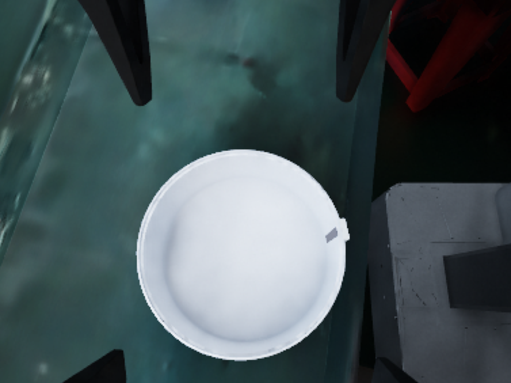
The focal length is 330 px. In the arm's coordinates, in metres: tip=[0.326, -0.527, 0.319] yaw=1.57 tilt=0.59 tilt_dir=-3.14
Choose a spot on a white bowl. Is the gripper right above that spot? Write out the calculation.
White bowl: pixel (258, 258)
Where the gripper would land: (255, 317)
Error right in the image ≈ 0.000 m
Error up in the image ≈ 0.057 m
Image right, in the arm's axes = (cos(yaw), sin(yaw)) = (cos(1.57), sin(1.57)) = (0.001, 1.000)
Image up, in the arm's axes = (-sin(yaw), cos(yaw)) = (-1.000, 0.001)
Move = error right × image right + error up × image up = 0.000 × (0.001, 1.000) + 0.057 × (-1.000, 0.001) = (-0.057, 0.000) m
Goal = tip + move = (0.326, -0.527) + (-0.057, 0.000) = (0.269, -0.527) m
Distance to move = √((-0.057)² + 0.000²) = 0.057 m
Lined up (within 0.02 m)? 0.057 ≥ 0.02, so no
